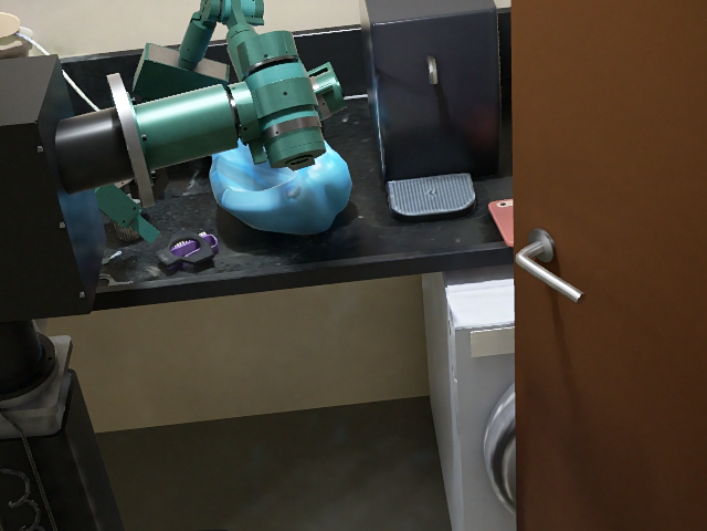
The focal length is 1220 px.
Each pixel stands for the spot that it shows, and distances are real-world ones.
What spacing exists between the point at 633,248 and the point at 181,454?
5.657 feet

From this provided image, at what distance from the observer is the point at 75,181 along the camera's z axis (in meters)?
1.460

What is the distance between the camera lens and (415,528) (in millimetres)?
2756

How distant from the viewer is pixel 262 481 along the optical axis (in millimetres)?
2908

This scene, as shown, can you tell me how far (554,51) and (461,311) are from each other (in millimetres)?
663

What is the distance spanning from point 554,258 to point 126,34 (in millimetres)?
1128

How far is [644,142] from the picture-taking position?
1438 mm

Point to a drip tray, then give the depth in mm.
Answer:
[458,198], 2167 mm

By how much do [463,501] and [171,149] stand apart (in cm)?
111.0

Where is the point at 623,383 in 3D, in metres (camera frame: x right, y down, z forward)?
(0.373, 0.162, 1.686)

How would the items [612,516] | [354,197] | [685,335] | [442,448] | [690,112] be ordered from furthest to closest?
[442,448]
[354,197]
[612,516]
[685,335]
[690,112]

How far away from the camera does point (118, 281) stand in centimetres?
210.0

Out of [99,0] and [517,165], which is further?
[99,0]

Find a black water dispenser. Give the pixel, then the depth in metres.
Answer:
(440, 120), 2.127 metres

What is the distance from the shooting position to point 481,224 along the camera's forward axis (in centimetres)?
213.7

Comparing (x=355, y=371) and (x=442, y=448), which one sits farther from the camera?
(x=355, y=371)

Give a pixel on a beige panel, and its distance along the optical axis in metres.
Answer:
[489,337], 2.066 metres

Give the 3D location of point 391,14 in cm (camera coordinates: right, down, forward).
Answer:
(6.4, -42.0, 205.2)

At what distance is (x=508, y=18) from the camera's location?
2.438 metres

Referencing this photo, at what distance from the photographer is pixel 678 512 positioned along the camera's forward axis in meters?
1.715
